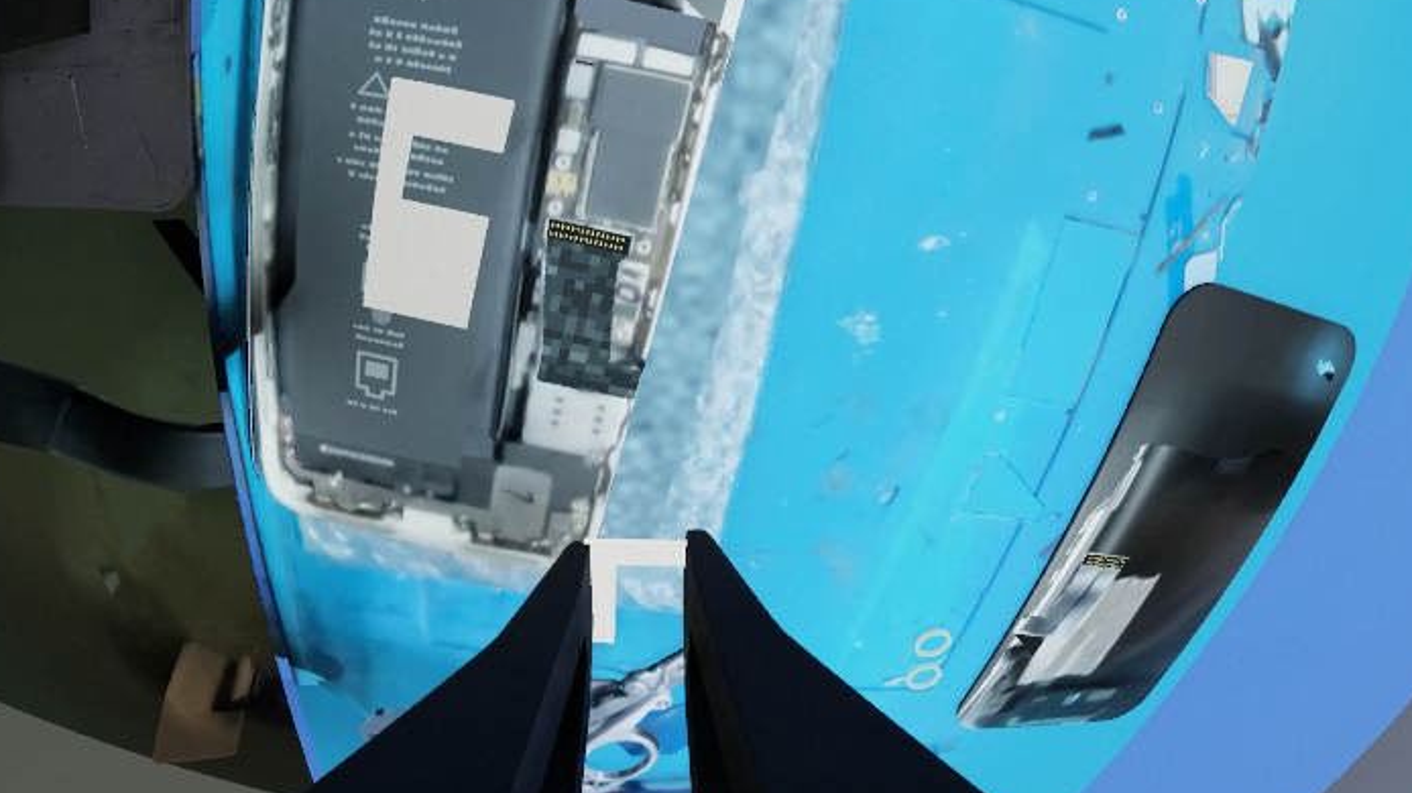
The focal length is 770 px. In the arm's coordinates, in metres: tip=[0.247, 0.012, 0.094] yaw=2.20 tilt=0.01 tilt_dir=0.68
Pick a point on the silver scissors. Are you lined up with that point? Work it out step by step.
Silver scissors: pixel (613, 720)
Going straight down, the gripper lands at: (639, 434)
Offset right in the image ≈ -0.007 m
Offset up in the image ≈ -0.091 m
Image right, in the arm's axes = (cos(yaw), sin(yaw)) = (cos(2.20), sin(2.20)) = (-0.589, 0.808)
Image up, in the arm's axes = (-sin(yaw), cos(yaw)) = (-0.808, -0.589)
Move = offset right × image right + offset up × image up = -0.007 × (-0.589, 0.808) + (-0.091) × (-0.808, -0.589) = (0.078, 0.048) m
Target = tip + move = (0.247, 0.012) + (0.078, 0.048) = (0.325, 0.060) m
Distance to move = √(0.078² + 0.048²) = 0.092 m
Lined up (within 0.02 m)? 0.092 ≥ 0.02, so no
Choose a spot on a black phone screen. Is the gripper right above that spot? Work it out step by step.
Black phone screen: pixel (1207, 421)
Going straight down, the gripper lands at: (639, 434)
Offset right in the image ≈ 0.133 m
Offset up in the image ≈ 0.001 m
Image right, in the arm's axes = (cos(yaw), sin(yaw)) = (cos(2.20), sin(2.20)) = (-0.589, 0.808)
Image up, in the arm's axes = (-sin(yaw), cos(yaw)) = (-0.808, -0.589)
Move = offset right × image right + offset up × image up = 0.133 × (-0.589, 0.808) + 0.001 × (-0.808, -0.589) = (-0.079, 0.107) m
Target = tip + move = (0.247, 0.012) + (-0.079, 0.107) = (0.168, 0.119) m
Distance to move = √((-0.079)² + 0.107²) = 0.133 m
Lined up (within 0.02 m)? 0.133 ≥ 0.02, so no
